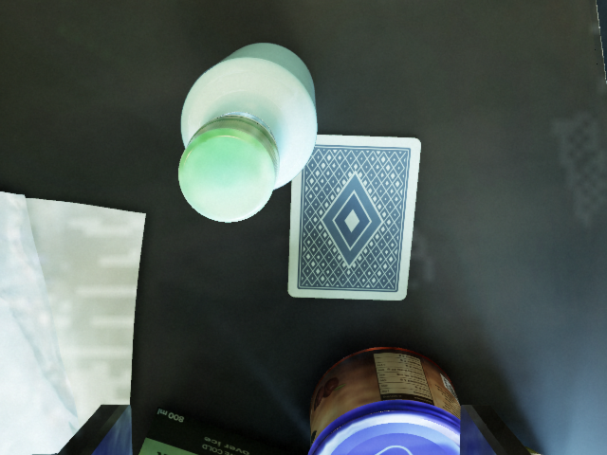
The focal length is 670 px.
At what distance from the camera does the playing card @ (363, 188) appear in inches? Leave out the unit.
13.4
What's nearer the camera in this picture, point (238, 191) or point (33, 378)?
point (238, 191)
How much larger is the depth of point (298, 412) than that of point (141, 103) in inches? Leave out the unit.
2.2
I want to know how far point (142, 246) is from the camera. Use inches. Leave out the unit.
13.9
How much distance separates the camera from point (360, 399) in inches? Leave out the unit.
12.9
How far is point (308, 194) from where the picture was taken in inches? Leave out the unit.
13.4
